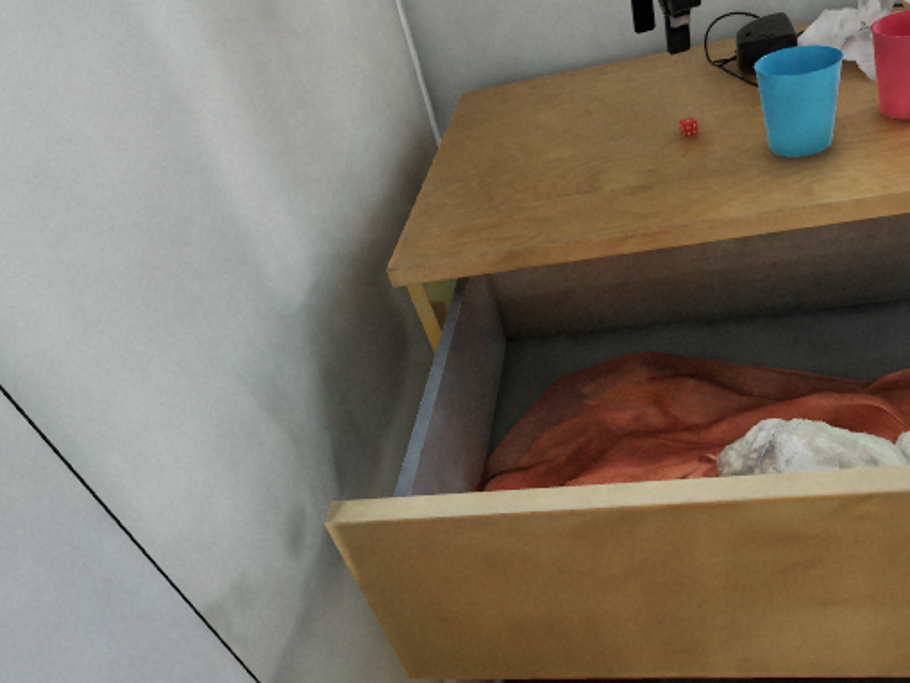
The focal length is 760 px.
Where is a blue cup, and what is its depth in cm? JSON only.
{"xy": [798, 101], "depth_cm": 67.8}
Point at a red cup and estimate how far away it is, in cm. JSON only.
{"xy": [905, 67], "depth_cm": 69.4}
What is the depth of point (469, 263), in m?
0.712
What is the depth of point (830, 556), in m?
0.488
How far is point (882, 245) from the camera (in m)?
0.818
